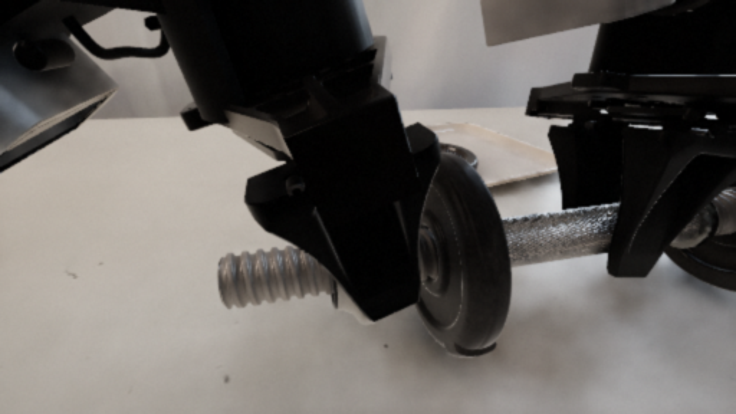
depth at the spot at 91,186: 0.371 m
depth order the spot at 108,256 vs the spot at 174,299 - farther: The spot at 108,256
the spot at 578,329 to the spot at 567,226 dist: 0.060 m
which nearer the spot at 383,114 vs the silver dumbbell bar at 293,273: The spot at 383,114
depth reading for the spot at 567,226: 0.179 m
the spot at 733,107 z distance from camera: 0.145 m
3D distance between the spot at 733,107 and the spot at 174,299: 0.286 m
